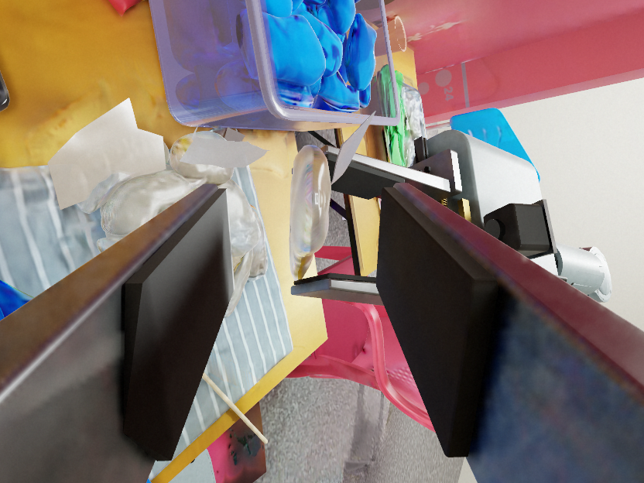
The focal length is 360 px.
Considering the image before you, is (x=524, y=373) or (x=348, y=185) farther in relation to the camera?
(x=348, y=185)

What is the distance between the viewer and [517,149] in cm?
135.2

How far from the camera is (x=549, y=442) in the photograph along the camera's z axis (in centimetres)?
3.5

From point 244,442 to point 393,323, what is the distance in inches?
40.31

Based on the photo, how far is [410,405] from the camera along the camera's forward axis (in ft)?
2.76

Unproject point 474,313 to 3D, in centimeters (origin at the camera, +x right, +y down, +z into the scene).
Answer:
(1.8, 0.9, 4.4)

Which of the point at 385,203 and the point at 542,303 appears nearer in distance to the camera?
the point at 542,303

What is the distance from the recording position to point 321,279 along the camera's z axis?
0.15m

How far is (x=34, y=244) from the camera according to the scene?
0.813 feet

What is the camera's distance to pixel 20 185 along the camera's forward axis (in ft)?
0.79

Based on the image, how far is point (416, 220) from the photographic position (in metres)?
0.07

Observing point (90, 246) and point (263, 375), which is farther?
point (263, 375)

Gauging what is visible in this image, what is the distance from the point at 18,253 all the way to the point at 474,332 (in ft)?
0.98

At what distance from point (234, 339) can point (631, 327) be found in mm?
407

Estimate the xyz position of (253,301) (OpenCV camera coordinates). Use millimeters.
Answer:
(-83, 71, 435)

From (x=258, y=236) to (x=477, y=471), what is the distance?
0.37 meters

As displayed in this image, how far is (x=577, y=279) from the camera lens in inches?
11.08
